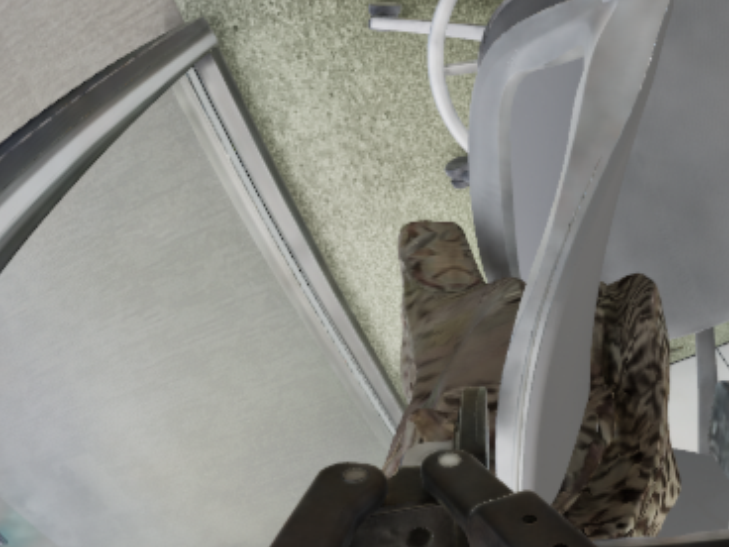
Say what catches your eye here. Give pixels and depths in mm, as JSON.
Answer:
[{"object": "office chair", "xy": [561, 141], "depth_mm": 346}]

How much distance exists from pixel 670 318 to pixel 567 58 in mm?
437

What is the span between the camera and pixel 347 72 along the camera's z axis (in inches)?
48.72

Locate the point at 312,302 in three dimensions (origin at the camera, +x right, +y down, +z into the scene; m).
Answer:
(-0.127, 0.068, 1.468)

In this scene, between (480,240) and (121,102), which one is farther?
(121,102)

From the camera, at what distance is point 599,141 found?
0.552ft

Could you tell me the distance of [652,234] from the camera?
59.2 cm

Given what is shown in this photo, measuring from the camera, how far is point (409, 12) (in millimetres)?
1166

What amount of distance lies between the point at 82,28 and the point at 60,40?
62 millimetres

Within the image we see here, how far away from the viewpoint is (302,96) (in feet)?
4.156

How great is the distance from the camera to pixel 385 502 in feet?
0.365

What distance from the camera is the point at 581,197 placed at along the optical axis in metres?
0.156

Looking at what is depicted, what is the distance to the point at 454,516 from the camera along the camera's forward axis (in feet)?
0.332

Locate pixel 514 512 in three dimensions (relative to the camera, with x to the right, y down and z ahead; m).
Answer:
(0.023, 0.038, 0.088)

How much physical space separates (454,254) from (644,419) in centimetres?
20.8

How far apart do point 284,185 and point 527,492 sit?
1311mm
